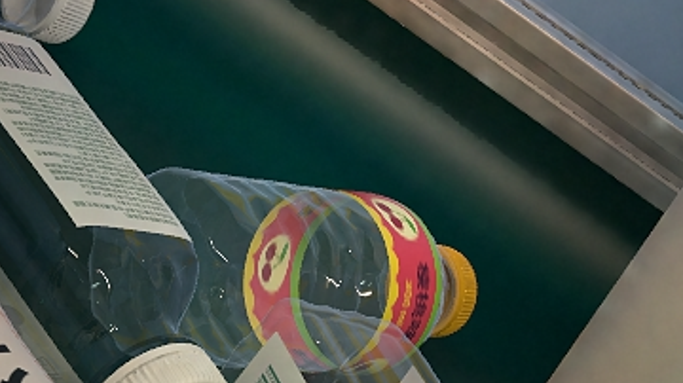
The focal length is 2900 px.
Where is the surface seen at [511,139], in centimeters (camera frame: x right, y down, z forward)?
(6.3, -1.9, 108.1)

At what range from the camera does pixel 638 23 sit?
1.089m

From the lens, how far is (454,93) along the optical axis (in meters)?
1.079

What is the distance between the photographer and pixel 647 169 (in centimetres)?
104.1

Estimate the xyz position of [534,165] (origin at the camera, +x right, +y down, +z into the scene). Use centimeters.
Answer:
(7.2, -1.0, 108.3)

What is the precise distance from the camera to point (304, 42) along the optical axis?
1073 mm

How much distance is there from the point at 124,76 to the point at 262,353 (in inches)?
8.83

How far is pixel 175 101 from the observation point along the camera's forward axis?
1022mm

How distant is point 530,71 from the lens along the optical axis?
104.2cm

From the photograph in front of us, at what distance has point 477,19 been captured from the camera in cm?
103.8

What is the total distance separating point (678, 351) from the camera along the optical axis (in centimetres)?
82.8

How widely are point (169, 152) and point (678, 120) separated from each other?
0.616ft

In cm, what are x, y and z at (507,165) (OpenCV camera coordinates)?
(6.2, -1.0, 108.2)

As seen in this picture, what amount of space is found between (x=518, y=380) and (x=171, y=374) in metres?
0.281

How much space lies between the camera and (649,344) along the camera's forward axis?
0.835 m
